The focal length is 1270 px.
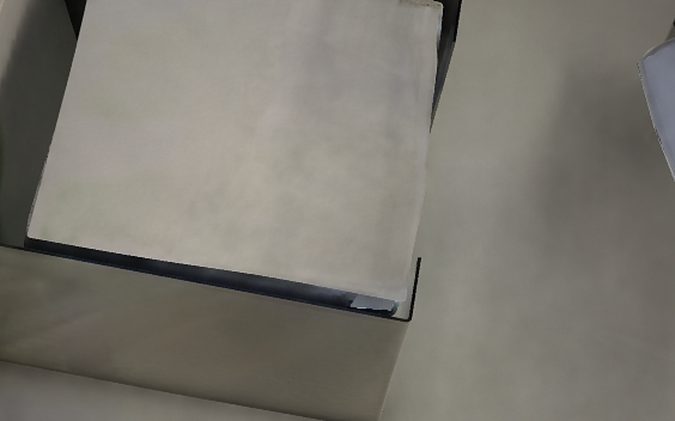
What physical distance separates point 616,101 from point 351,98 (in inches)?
7.97

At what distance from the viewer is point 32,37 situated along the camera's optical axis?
19.16 inches

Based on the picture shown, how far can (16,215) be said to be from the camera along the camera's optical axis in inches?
19.65

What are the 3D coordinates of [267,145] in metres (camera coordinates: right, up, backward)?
(-0.023, 0.022, -0.422)

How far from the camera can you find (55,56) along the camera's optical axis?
519mm

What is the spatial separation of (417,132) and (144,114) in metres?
0.093

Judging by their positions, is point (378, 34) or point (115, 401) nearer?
point (378, 34)

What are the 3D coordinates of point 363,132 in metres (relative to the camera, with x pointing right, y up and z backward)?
(0.009, 0.027, -0.432)

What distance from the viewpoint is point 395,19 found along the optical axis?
1.496 ft

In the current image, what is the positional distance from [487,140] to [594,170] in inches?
1.97

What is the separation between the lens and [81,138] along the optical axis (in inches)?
16.11

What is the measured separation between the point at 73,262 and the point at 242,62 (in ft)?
0.290

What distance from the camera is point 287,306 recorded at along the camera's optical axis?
418mm

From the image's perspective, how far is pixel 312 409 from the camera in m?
0.501

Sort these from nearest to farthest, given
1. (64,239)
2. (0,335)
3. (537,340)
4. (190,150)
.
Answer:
(64,239)
(190,150)
(0,335)
(537,340)

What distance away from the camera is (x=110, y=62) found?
426 mm

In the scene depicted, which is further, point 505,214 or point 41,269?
point 505,214
